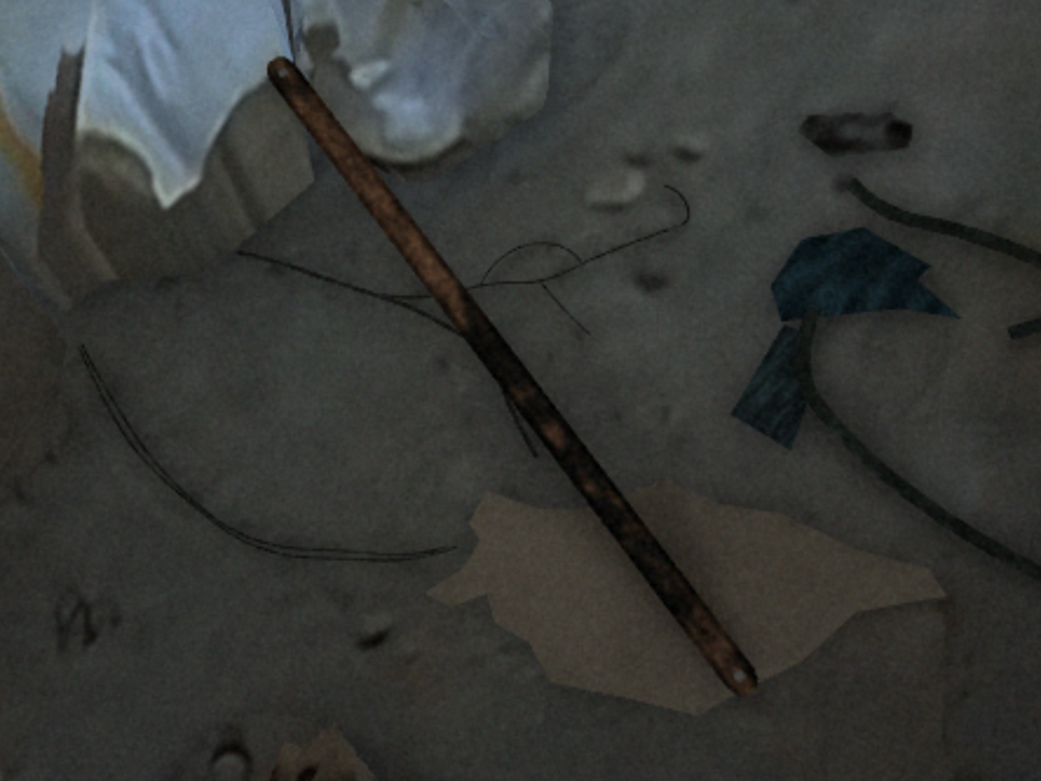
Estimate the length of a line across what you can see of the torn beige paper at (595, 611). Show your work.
Physical span: about 11.6 cm
Edges: (469, 522), (721, 701)
Span in the image = sqrt((721 - 469)^2 + (701 - 522)^2) = 309 px
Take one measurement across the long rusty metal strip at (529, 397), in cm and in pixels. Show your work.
Physical span: about 30.8 cm
Edges: (274, 59), (750, 691)
Span in the image = sqrt((750 - 274)^2 + (691 - 59)^2) = 791 px
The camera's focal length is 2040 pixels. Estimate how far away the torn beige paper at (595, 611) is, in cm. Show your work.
Distance = focal length * physical span / span in the image = 2040 * 11.6 / 309 = 76.6 cm
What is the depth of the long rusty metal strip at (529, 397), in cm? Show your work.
Distance = focal length * physical span / span in the image = 2040 * 30.8 / 791 = 79.4 cm
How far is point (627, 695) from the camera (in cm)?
73.5
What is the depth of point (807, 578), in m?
0.739
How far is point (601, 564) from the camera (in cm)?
75.7
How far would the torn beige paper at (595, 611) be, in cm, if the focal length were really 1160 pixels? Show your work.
Distance = focal length * physical span / span in the image = 1160 * 11.6 / 309 = 43.5 cm
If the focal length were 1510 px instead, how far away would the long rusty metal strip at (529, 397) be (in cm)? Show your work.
Distance = focal length * physical span / span in the image = 1510 * 30.8 / 791 = 58.8 cm
